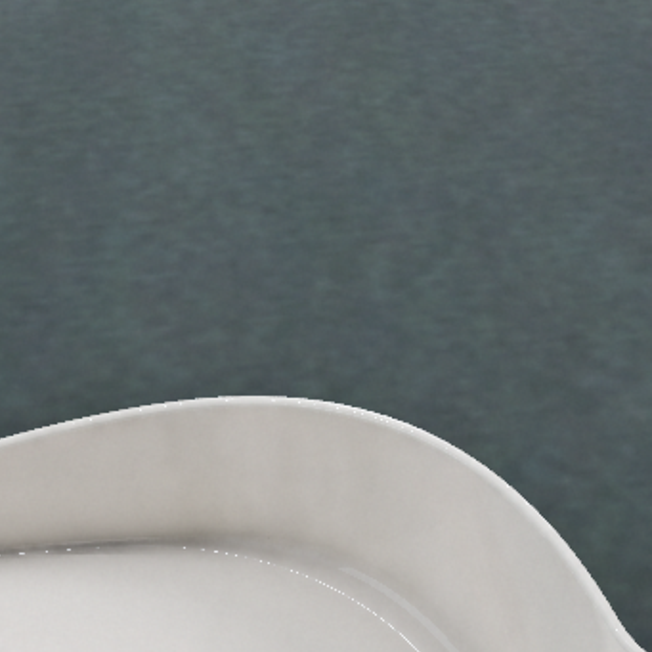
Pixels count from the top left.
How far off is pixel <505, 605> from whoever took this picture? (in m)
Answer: The camera is 0.264 metres from pixel <505, 605>.
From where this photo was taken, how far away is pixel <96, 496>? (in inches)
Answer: It's roughly 11.9 inches from the lens.
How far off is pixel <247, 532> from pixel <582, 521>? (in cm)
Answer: Roughly 8.7 centimetres in a straight line.
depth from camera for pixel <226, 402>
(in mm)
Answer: Looks like 281 millimetres.
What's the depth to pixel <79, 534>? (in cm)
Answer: Close to 31.0 centimetres.
